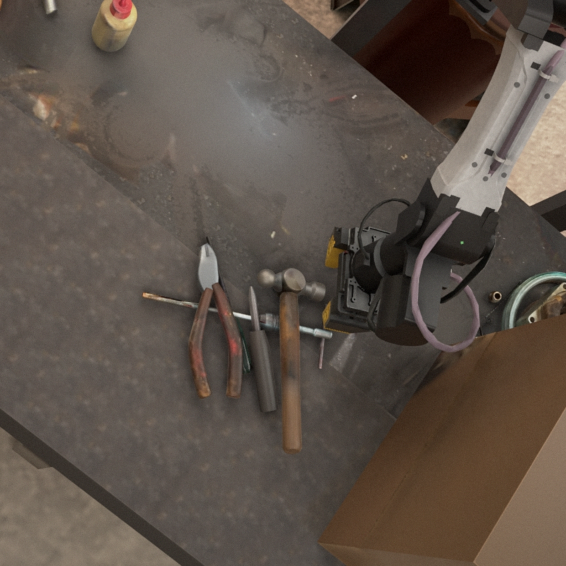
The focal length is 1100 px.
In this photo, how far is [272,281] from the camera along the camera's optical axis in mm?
1291

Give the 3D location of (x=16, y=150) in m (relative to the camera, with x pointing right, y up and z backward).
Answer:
(-0.305, 0.152, -1.256)

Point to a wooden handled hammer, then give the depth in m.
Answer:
(286, 288), 1.295 m

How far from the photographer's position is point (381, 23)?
154.7 centimetres

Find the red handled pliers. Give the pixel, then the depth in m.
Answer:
(209, 270), 1.274 m

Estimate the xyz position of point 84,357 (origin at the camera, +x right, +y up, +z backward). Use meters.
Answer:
(-0.224, -0.084, -1.239)

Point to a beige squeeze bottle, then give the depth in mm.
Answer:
[108, 37], 1270 mm

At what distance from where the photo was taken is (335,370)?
1.334 m

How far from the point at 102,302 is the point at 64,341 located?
0.063 meters

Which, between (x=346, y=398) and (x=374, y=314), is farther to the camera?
(x=346, y=398)

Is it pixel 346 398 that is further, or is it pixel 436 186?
pixel 346 398

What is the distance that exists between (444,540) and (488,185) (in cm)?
33.7

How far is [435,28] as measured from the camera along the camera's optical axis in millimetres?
1679

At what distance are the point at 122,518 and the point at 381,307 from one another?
392 millimetres

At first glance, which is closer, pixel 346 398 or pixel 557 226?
pixel 346 398

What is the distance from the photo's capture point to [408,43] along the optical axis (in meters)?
1.741

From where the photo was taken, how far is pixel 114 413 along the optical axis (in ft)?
4.063

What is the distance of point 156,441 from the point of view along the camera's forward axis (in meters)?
1.248

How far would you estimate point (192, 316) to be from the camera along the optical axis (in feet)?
4.225

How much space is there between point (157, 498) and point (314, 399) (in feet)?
0.730
